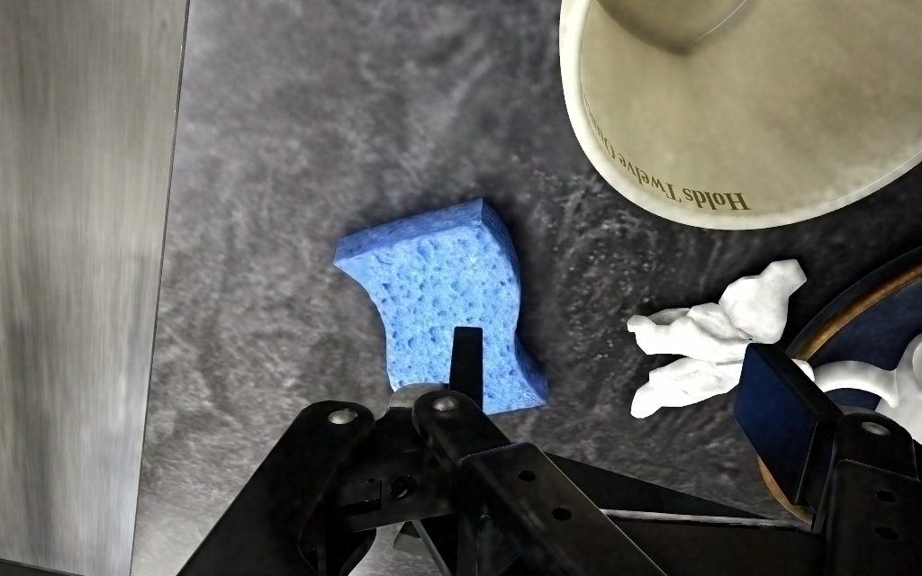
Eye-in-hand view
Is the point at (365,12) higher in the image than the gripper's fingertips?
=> Yes
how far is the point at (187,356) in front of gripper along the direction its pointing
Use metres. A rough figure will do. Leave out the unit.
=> 0.17
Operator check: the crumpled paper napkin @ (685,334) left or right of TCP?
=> right
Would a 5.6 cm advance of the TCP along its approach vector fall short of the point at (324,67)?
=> Yes
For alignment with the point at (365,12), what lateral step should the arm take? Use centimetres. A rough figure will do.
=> left by 8
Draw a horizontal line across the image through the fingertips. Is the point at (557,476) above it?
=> No
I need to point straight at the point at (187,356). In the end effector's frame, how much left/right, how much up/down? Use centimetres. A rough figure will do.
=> left by 20, then down by 8
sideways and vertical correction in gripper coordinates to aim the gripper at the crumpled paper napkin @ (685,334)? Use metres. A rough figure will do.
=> right by 0.06, then down by 0.05
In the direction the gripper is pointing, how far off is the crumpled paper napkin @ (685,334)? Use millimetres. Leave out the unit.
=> 124
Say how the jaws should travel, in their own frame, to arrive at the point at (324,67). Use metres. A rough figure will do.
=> left by 0.10, then up by 0.07, then forward by 0.11
